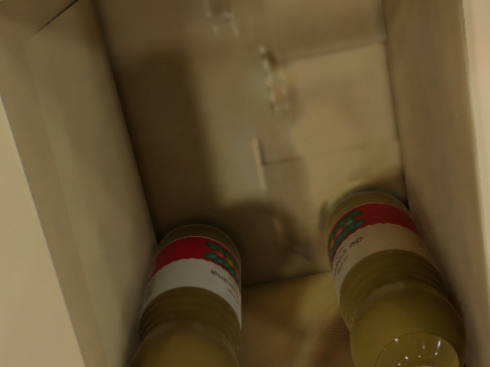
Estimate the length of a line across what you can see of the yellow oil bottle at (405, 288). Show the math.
Physical size: about 7.6 cm
Edge pixels: (338, 305), (442, 279)
Size in the image = sqrt((442 - 338)^2 + (305 - 279)^2) = 107 px
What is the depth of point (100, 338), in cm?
52.0
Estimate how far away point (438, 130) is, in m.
0.518
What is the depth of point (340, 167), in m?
0.717
